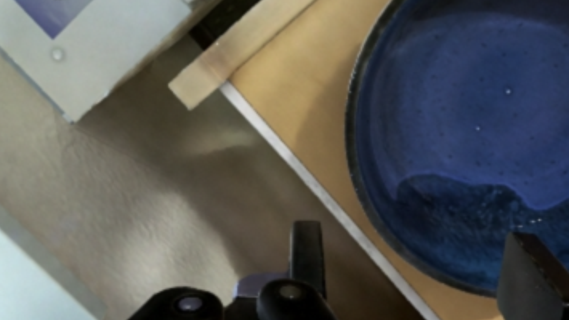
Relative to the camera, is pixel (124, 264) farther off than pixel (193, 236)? no
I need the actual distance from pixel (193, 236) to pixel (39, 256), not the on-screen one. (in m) about 0.198 m
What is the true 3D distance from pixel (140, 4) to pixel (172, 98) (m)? about 0.256 m
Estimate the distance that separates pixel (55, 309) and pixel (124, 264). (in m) about 0.083 m
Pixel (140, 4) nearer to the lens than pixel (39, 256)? no
